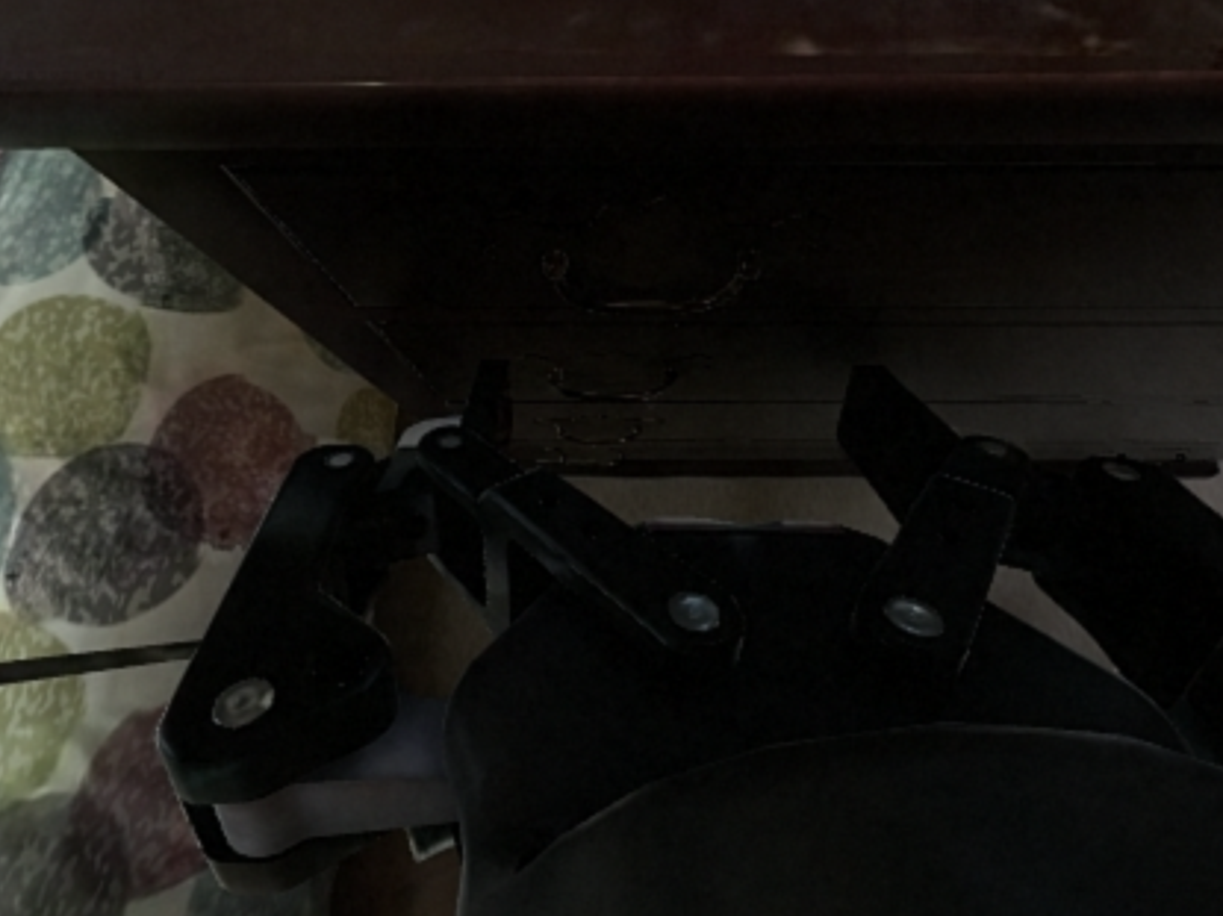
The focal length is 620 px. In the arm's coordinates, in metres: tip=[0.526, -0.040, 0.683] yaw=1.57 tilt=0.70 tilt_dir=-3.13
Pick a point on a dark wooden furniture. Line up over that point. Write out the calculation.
Dark wooden furniture: at (587, 254)
Spot straight below the gripper: (592, 506)
Error right in the image ≈ -0.023 m
Error up in the image ≈ 0.046 m
Image right, in the arm's axes = (cos(yaw), sin(yaw)) = (cos(1.57), sin(1.57)) = (0.001, 1.000)
Image up, in the arm's axes = (-sin(yaw), cos(yaw)) = (-1.000, 0.001)
Move = error right × image right + error up × image up = -0.023 × (0.001, 1.000) + 0.046 × (-1.000, 0.001) = (-0.046, -0.023) m
New position = tip + move = (0.526, -0.040) + (-0.046, -0.023) = (0.480, -0.063) m
Distance to move = √((-0.046)² + (-0.023)²) = 0.051 m
Already lined up (within 0.02 m)? 0.051 ≥ 0.02, so no
